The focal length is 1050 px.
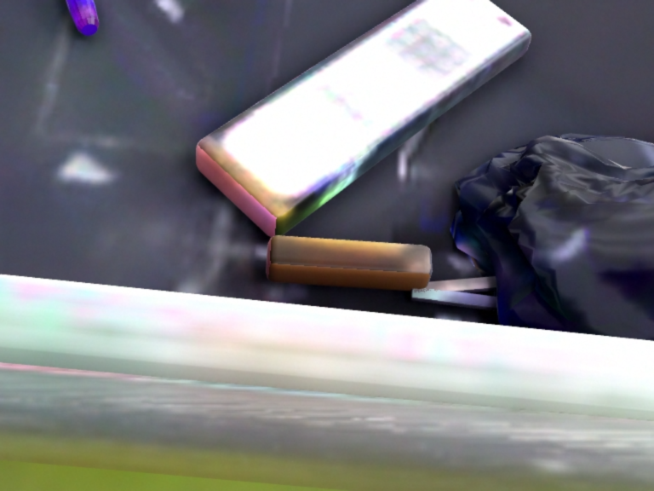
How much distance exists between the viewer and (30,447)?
0.759 ft

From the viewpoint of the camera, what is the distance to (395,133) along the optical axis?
46.9 centimetres

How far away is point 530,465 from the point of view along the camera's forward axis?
24.8 cm

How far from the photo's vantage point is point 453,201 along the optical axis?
0.47 meters

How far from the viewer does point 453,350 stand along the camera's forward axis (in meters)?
0.28

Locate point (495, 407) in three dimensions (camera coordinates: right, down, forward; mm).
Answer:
(45, 43, 279)

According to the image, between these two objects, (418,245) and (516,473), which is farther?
(418,245)

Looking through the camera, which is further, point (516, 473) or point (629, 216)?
point (629, 216)

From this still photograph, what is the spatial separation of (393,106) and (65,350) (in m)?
0.24

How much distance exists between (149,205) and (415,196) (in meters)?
0.12

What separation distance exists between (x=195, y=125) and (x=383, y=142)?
3.44 inches

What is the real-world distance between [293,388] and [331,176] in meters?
0.18

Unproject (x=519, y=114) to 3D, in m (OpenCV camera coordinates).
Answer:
(0.092, -0.063, 0.504)

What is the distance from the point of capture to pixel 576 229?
0.44 meters

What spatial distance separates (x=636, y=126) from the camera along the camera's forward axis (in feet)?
1.66

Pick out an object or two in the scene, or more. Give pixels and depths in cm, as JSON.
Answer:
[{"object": "purple marker pen", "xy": [80, 8], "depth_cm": 49.8}, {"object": "white remote control", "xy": [358, 81], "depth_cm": 48.1}]

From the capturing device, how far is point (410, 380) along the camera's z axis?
10.92 inches
